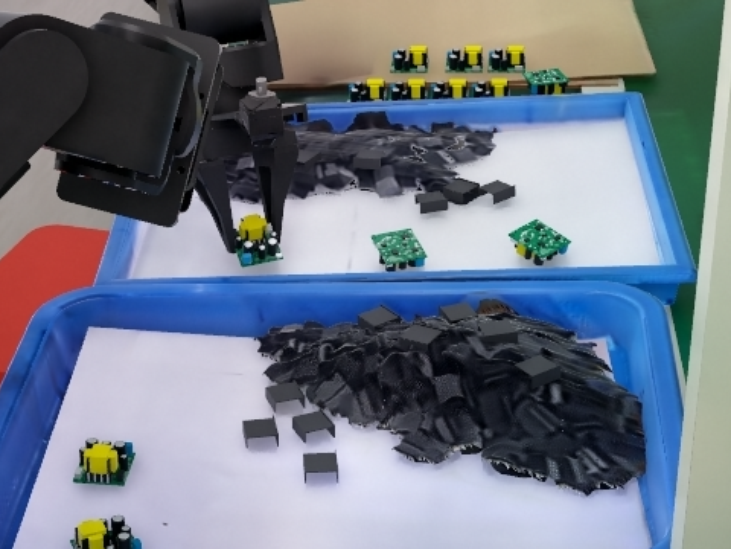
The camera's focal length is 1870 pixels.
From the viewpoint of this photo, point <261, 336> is 1.32m away.
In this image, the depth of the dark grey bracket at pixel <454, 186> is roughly 1.51m.
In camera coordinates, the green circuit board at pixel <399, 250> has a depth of 1.39m.
